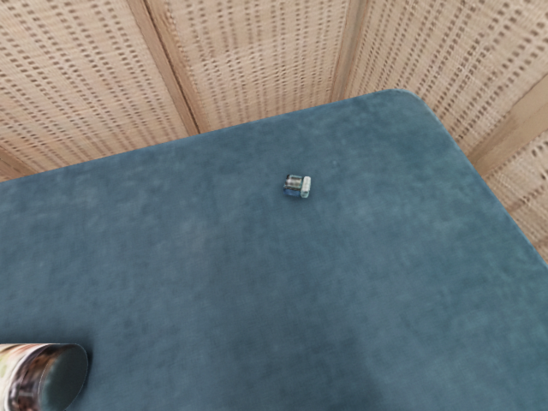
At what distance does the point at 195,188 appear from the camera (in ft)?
1.376

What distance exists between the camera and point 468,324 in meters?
0.326

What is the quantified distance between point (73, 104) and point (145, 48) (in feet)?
0.744

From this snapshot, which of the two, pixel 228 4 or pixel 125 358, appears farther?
pixel 228 4

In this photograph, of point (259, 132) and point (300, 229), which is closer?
point (300, 229)

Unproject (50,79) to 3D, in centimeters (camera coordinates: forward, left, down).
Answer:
(56.9, 46.7, -26.4)

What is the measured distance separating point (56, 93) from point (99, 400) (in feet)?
2.029

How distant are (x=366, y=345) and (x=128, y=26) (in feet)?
2.208

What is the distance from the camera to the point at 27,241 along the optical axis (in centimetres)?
38.8

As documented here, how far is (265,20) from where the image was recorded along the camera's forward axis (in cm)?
62.4

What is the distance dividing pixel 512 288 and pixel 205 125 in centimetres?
75.2

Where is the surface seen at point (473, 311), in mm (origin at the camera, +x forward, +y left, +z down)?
(332, -243, 129)

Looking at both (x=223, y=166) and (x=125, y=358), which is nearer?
(x=125, y=358)

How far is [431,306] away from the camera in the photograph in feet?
1.102

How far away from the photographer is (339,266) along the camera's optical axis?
1.183 ft

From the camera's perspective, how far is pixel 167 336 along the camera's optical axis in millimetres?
329

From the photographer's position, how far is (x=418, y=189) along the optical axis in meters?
0.408
